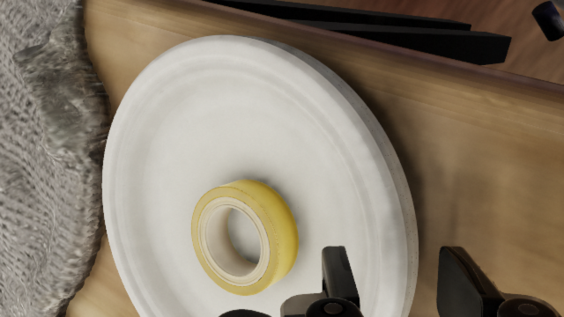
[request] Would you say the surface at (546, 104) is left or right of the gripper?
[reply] Right
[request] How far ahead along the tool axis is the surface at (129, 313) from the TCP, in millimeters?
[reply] 126 mm
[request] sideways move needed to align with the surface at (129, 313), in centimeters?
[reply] Left by 12.0 cm
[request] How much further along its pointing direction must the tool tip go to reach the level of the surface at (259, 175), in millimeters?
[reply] 60 mm
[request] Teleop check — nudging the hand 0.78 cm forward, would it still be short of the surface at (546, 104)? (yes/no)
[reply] Yes
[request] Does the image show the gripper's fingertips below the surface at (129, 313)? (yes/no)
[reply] No
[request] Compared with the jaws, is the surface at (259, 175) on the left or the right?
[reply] Left
